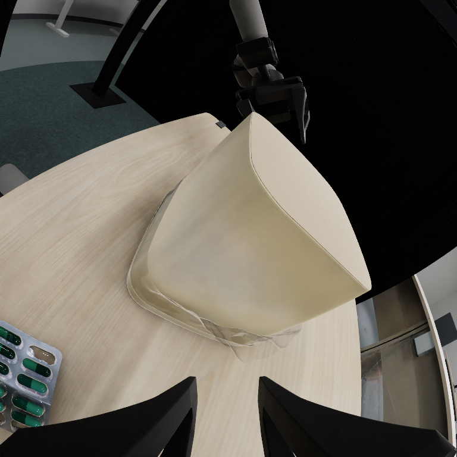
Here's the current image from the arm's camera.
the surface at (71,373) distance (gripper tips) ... 4.7 in
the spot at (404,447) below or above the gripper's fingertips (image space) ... below
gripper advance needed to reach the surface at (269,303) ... 2.8 in
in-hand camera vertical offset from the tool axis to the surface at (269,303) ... 0.7 in up
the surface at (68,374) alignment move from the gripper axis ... 4.4 in left, 1.3 in down
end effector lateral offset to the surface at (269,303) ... 1.1 in right
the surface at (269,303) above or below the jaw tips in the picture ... above
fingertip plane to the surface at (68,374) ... 1.2 in
